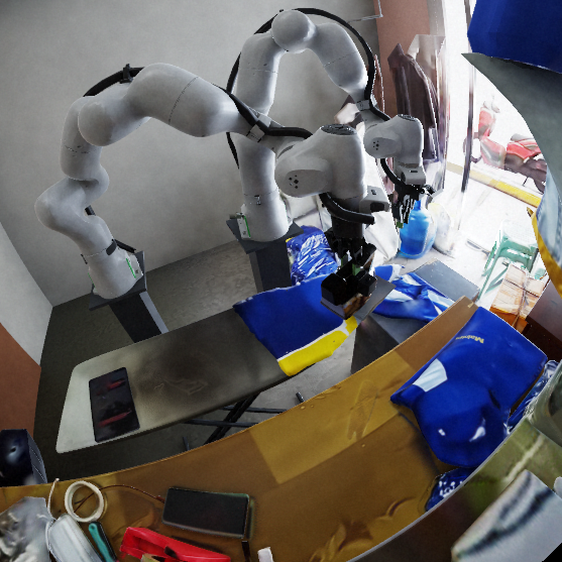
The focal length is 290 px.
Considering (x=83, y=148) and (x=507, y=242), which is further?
(x=507, y=242)

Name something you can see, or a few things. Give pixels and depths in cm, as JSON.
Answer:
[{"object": "folded blue shirt", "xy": [497, 357], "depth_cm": 46.8}, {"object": "dark grey ironing board", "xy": [205, 365], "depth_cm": 74.3}]

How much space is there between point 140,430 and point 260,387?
0.321 metres

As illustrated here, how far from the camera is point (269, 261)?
105.2 cm

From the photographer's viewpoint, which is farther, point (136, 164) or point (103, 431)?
point (136, 164)

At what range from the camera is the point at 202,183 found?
7.087ft

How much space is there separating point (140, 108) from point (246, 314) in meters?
0.628

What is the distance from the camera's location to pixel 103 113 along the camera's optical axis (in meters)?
0.375

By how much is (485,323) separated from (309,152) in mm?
520

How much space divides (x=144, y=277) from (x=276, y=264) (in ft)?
1.549

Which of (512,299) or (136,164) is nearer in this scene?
(512,299)

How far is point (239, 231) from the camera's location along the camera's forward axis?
100.3 cm

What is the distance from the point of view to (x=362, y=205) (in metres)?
0.541

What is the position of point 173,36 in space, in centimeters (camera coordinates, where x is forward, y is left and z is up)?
(139.3, 71.8, 165.6)

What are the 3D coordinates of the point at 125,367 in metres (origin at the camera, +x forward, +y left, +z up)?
(0.740, 0.441, -0.263)

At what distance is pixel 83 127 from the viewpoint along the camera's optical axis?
0.385m

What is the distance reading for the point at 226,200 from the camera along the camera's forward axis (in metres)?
2.340

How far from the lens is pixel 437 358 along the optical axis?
0.518m
